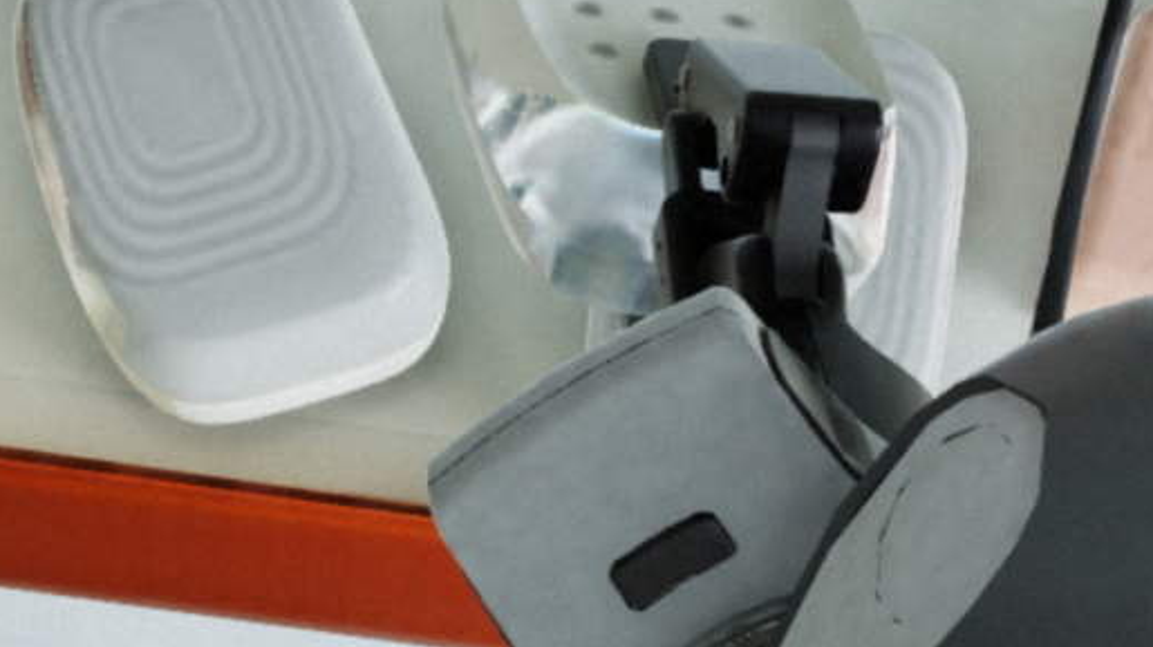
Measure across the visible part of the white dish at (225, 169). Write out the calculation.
Physical size ≈ 8.9 cm
Edge pixels: (49, 215), (391, 101)
Size in pixels = √((391 - 49)² + (215 - 101)²) = 360 px
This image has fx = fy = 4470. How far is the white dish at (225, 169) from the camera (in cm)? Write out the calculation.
Distance = focal length × physical size / size in pixels = 4470 × 8.9 / 360 = 110.5 cm
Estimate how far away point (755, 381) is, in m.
0.743
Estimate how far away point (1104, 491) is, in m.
0.645
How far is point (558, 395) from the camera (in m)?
0.753
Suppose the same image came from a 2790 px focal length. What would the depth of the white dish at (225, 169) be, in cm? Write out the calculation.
Distance = focal length × physical size / size in pixels = 2790 × 8.9 / 360 = 69.0 cm
